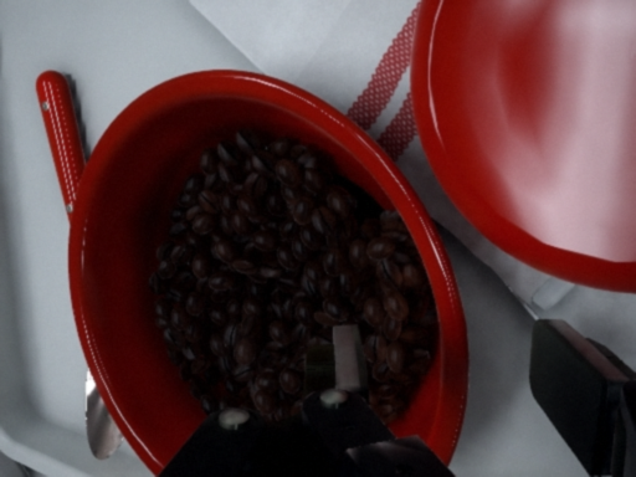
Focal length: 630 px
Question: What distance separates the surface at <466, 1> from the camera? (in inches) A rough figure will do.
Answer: Somewhere near 4 in.

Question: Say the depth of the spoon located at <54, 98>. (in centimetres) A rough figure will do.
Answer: Roughly 30 cm.

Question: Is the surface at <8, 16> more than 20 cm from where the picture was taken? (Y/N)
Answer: Y.

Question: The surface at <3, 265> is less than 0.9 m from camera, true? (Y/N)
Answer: Y.

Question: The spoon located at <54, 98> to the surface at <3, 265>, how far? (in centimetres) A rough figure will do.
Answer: The distance is about 11 cm.

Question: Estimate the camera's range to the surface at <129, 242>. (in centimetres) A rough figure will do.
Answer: The camera is 25 cm from the surface at <129, 242>.

